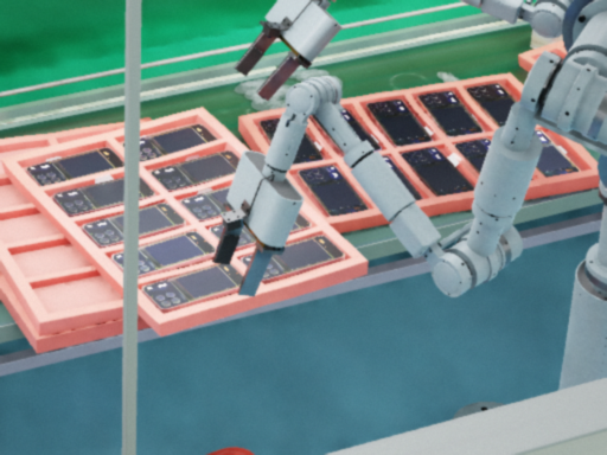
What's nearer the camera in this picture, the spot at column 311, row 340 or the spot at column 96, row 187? The spot at column 96, row 187
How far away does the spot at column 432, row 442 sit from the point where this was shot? 1.81 metres
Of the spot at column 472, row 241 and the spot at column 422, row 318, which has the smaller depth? The spot at column 472, row 241
